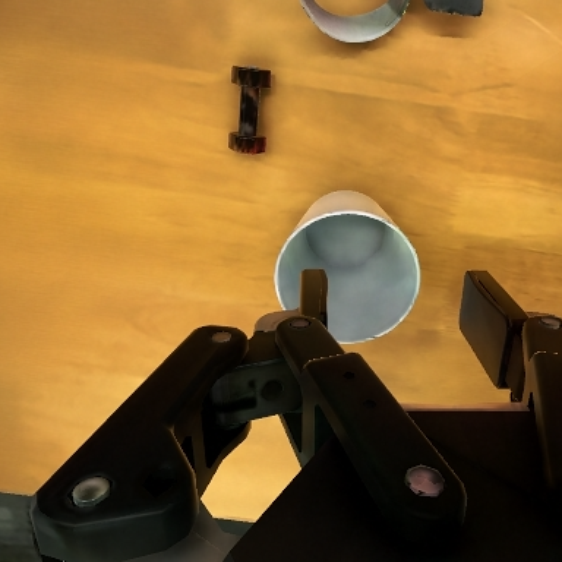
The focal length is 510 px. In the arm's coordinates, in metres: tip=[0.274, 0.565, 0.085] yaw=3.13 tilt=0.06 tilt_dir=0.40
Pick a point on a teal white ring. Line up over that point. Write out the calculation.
Teal white ring: at (340, 31)
Where the gripper would land: (364, 175)
Error right in the image ~ -0.019 m
Error up in the image ~ 0.083 m
Image right, in the arm's axes = (cos(yaw), sin(yaw)) = (cos(3.13), sin(3.13)) = (-1.000, 0.012)
Image up, in the arm's axes = (-sin(yaw), cos(yaw)) = (-0.012, -1.000)
Move = error right * image right + error up * image up = -0.019 * (-1.000, 0.012) + 0.083 * (-0.012, -1.000) = (0.018, -0.083) m
New position = tip + move = (0.274, 0.565) + (0.018, -0.083) = (0.292, 0.482) m
Length of the move = sqrt(0.018**2 + (-0.083)**2) = 0.085 m
Lined up already (within 0.02 m)? 0.085 >= 0.02, so no
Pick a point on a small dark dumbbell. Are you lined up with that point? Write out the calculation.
Small dark dumbbell: at (253, 139)
Where the gripper would land: (364, 175)
Error right in the image ~ -0.067 m
Error up in the image ~ 0.025 m
Image right, in the arm's axes = (cos(yaw), sin(yaw)) = (cos(3.13), sin(3.13)) = (-1.000, 0.012)
Image up, in the arm's axes = (-sin(yaw), cos(yaw)) = (-0.012, -1.000)
Move = error right * image right + error up * image up = -0.067 * (-1.000, 0.012) + 0.025 * (-0.012, -1.000) = (0.067, -0.026) m
New position = tip + move = (0.274, 0.565) + (0.067, -0.026) = (0.341, 0.539) m
Length of the move = sqrt(0.067**2 + (-0.026)**2) = 0.072 m
Lined up (within 0.02 m)? 0.072 >= 0.02, so no
